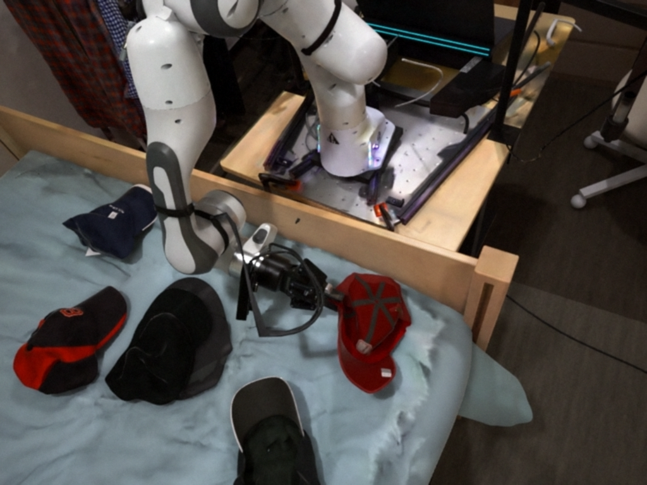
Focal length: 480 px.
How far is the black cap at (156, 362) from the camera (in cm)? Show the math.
Physical size ≈ 25.6 cm
Edge pixels: (134, 399), (198, 296)
Apparent size = √((198 - 134)² + (399 - 296)²) = 121 px
Distance = focal length · physical size / apparent size = 480 · 25.6 / 121 = 101.6 cm
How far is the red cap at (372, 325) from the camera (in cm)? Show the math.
Physical size ≈ 22.9 cm
Edge pixels: (362, 273), (384, 387)
Apparent size = √((384 - 362)² + (387 - 273)²) = 116 px
Distance = focal length · physical size / apparent size = 480 · 22.9 / 116 = 94.8 cm
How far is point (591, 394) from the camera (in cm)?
166.0
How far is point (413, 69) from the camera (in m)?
1.467
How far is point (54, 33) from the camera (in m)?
1.537
